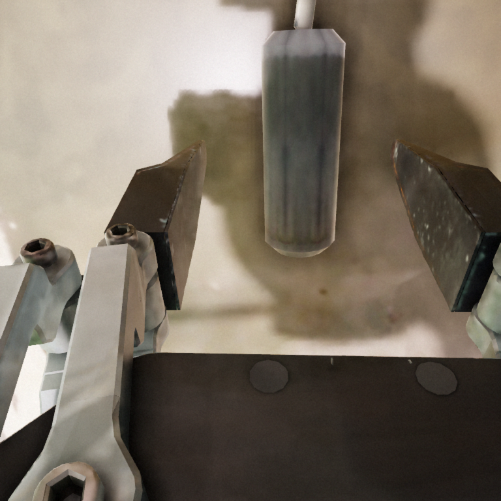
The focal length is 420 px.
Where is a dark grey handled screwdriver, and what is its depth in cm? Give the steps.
Location: (296, 132)
Opposite edges: (263, 128), (340, 128)
Apparent span = 340 - 263 = 77 px
Physical span ~ 2.6 cm
Distance = focal length * physical span / apparent span = 420 * 2.6 / 77 = 14.2 cm
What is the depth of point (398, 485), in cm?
4.0
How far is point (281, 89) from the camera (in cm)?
13.4
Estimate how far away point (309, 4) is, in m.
0.131
